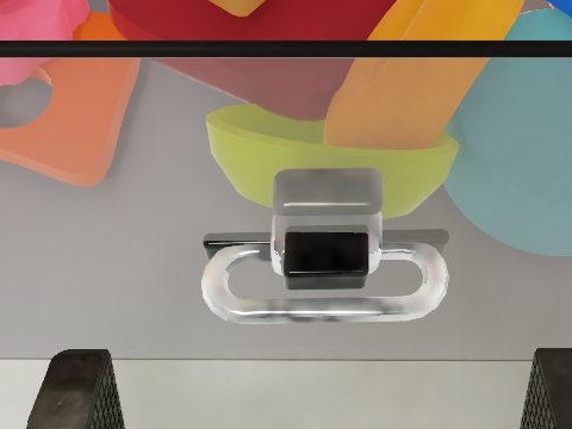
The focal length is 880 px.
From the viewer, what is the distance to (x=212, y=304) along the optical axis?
5.06 inches

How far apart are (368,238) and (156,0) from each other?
10.3 cm

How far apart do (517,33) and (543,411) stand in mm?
102

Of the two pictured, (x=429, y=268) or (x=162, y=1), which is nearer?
(x=429, y=268)

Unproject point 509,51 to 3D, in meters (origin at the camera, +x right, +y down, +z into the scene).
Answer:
(0.022, -0.016, 0.087)

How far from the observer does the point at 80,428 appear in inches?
4.41

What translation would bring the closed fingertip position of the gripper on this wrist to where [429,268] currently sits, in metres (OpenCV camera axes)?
(0.016, -0.019, 0.005)

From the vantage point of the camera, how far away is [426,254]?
131mm

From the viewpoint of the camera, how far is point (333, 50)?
88mm

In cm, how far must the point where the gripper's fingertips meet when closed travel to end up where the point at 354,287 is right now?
1.8

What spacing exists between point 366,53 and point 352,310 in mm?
50

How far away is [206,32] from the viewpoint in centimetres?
19.9

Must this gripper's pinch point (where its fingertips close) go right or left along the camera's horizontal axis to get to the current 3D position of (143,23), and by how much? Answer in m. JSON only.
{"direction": "left", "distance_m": 0.038}

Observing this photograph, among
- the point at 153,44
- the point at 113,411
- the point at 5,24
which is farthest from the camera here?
the point at 5,24

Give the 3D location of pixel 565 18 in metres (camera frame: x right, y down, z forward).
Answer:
(0.062, -0.044, 0.192)

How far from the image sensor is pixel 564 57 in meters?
0.088

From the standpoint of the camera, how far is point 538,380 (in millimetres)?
119

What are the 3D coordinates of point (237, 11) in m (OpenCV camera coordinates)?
(-0.010, -0.044, 0.189)

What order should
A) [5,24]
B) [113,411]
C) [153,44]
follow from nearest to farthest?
[153,44] → [113,411] → [5,24]

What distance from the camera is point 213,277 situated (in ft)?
0.425

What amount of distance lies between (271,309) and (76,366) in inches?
1.10

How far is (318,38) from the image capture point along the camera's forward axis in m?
0.198

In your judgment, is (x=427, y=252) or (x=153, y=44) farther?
(x=427, y=252)

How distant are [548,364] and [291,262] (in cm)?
3.8

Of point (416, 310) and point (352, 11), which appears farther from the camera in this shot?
point (352, 11)

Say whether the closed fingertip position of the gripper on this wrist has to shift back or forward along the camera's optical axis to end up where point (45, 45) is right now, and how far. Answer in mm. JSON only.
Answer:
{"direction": "back", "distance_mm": 36}
